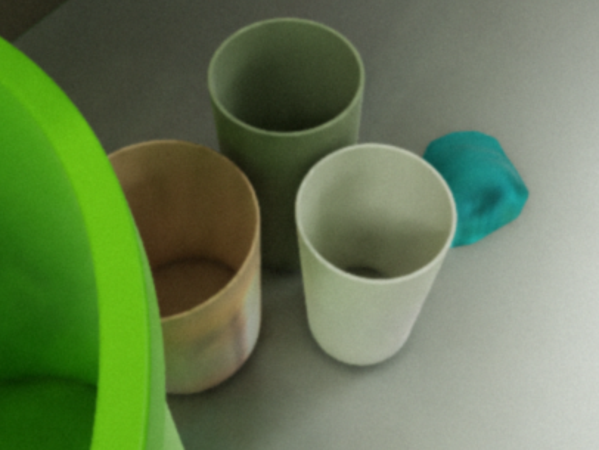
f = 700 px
the off-white cylindrical container at (368, 312) width, estimated: 82 millimeters
